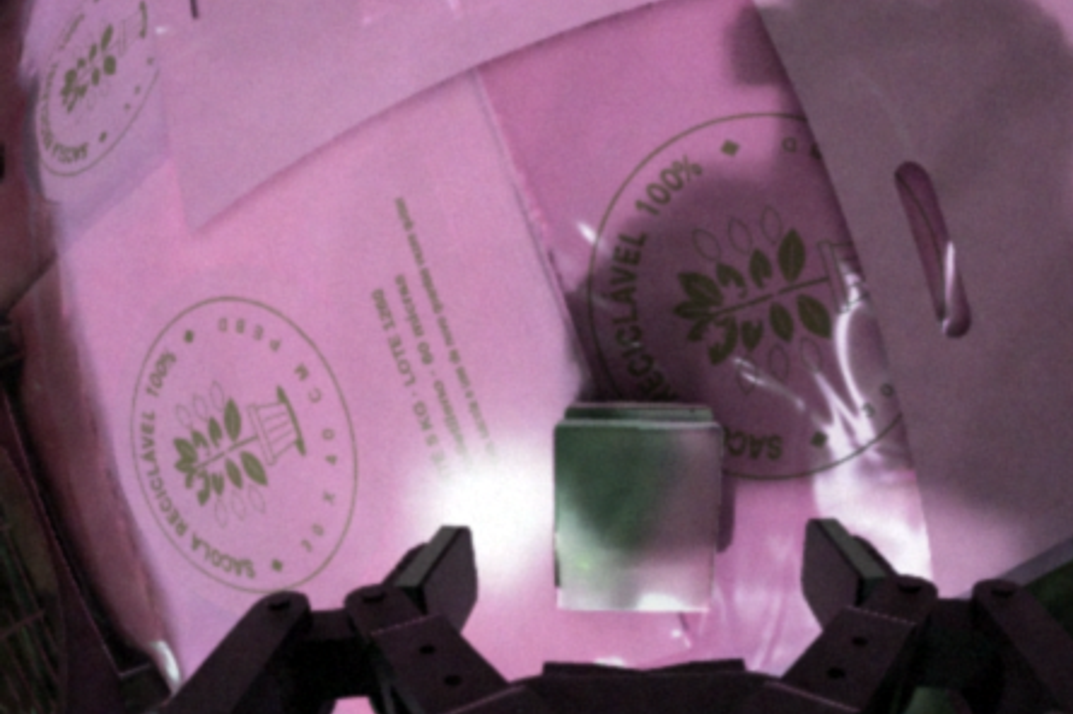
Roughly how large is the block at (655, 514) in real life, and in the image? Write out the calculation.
Actual size ~ 6.0 cm
Endpoints: (552, 513), (718, 516)
Size in the image = sqrt((718 - 552)**2 + (516 - 513)**2) = 166 px
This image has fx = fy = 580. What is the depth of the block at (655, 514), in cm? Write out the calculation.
Depth = focal length * actual size / size in the image = 580 * 6.0 / 166 = 21.0 cm
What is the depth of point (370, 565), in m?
0.25
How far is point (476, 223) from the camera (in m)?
0.22
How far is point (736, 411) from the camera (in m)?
0.24
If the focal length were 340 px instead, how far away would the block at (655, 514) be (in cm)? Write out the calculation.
Depth = focal length * actual size / size in the image = 340 * 6.0 / 166 = 12.3 cm
